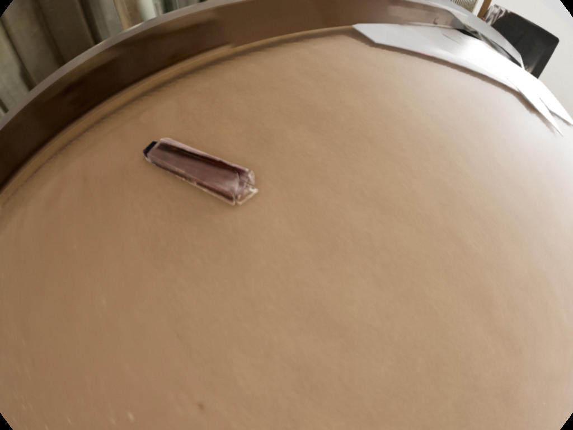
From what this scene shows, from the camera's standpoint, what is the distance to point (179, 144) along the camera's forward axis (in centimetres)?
19.3

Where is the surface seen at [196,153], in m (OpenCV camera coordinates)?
(-0.076, -0.052, 0.190)

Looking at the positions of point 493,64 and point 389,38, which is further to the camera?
point 493,64

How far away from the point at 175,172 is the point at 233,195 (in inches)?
2.34

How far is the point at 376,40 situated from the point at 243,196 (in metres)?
0.391

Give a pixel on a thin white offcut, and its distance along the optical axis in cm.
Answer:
[469, 58], 36.9 cm

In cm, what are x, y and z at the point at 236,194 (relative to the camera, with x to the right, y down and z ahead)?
(-3.9, -1.7, 18.6)

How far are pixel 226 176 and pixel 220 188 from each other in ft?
0.037

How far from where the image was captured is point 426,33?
1.292 feet

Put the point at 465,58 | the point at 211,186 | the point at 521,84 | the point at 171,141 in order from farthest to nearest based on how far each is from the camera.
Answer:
1. the point at 521,84
2. the point at 465,58
3. the point at 171,141
4. the point at 211,186

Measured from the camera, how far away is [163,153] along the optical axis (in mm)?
187

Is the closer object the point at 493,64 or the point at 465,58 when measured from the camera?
the point at 465,58

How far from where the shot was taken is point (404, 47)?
337mm

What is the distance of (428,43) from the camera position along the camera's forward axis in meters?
0.349

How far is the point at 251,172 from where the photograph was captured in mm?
183

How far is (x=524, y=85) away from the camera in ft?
1.326

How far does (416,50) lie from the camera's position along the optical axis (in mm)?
339

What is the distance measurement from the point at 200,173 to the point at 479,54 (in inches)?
31.68

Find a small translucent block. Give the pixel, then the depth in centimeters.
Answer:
(172, 152), 18.8 centimeters
